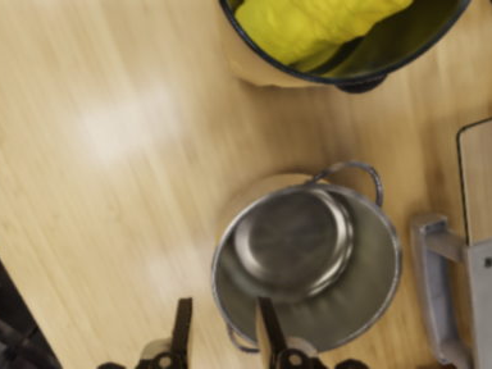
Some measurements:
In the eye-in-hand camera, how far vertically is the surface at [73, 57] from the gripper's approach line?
141 mm up
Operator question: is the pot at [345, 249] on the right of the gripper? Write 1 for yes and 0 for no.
1
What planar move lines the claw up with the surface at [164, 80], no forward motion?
40 mm to the left; 126 mm up
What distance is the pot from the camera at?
Around 235 mm
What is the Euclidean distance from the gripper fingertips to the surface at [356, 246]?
Around 133 mm
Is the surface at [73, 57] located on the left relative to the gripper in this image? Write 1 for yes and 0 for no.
1
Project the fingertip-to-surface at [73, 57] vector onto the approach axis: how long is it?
Around 82 mm
